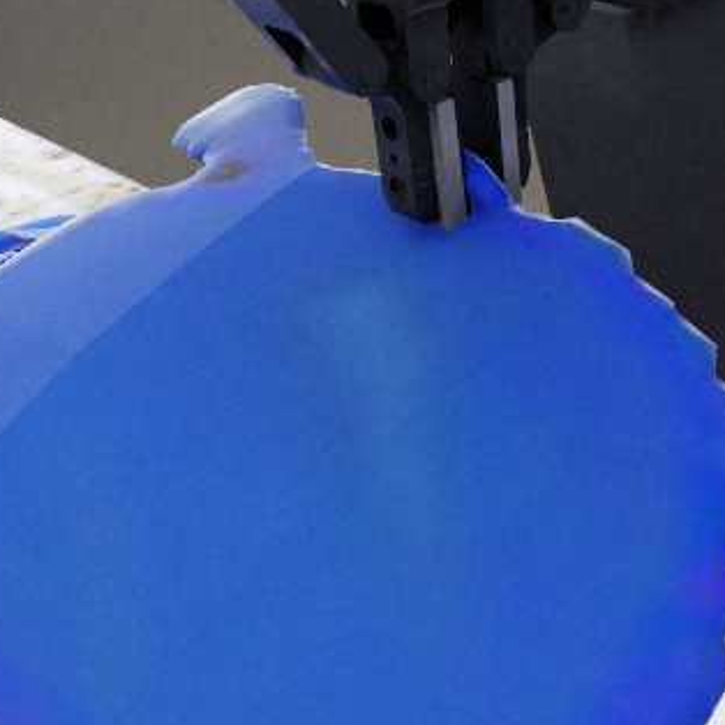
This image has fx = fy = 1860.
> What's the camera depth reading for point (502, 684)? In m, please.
Approx. 0.37 metres
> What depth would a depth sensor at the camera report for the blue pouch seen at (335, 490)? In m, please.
Approx. 0.41 metres
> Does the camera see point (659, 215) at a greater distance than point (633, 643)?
Yes
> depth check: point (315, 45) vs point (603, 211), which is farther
Point (603, 211)
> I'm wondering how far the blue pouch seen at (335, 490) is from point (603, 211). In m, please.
Approx. 0.98 metres
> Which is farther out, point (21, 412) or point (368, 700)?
Point (21, 412)
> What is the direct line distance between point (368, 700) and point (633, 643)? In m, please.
Approx. 0.05 metres
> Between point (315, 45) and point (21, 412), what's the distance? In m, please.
Approx. 0.13 metres
